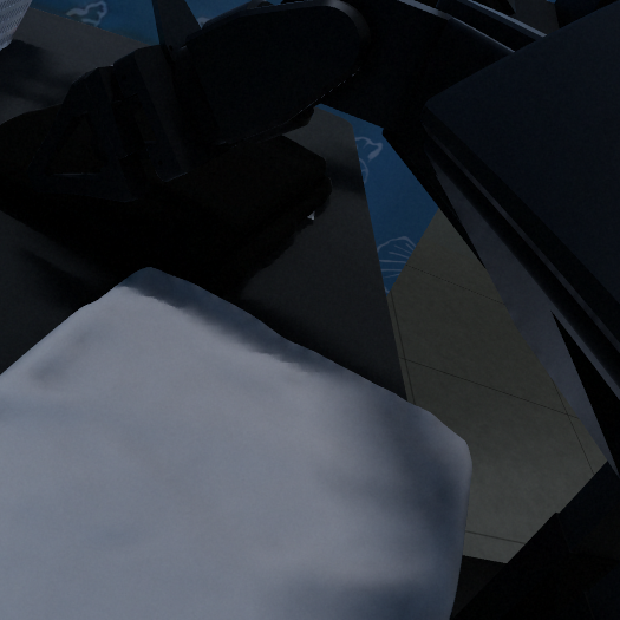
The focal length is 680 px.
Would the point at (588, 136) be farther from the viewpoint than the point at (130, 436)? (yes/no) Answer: No.
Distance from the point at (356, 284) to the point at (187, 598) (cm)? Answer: Roughly 32.6 cm.
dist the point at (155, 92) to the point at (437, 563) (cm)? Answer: Roughly 24.7 cm.
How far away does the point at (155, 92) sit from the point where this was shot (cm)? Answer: Roughly 30.9 cm.
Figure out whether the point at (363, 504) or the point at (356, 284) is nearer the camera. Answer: The point at (363, 504).
